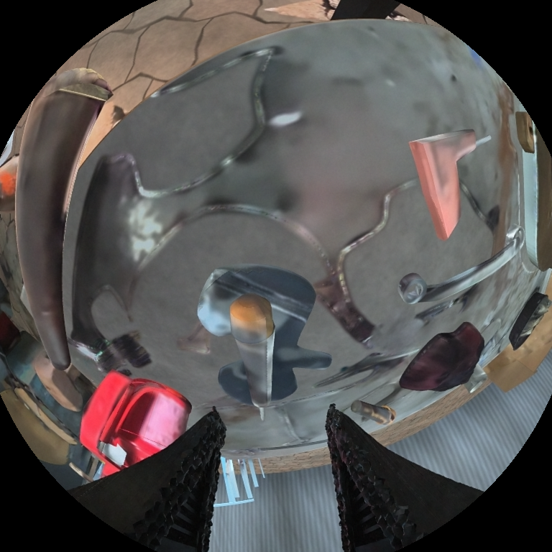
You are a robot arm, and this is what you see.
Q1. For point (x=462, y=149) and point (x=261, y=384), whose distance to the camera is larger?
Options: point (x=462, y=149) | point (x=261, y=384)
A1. point (x=261, y=384)

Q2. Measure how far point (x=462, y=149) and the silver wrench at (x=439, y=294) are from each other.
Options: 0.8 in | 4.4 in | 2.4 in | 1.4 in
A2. 4.4 in

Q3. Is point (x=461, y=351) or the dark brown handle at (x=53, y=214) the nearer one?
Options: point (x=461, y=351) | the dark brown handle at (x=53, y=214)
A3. the dark brown handle at (x=53, y=214)

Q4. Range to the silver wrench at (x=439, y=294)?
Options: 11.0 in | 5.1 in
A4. 5.1 in

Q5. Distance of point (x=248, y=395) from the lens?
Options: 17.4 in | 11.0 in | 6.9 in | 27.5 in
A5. 6.9 in

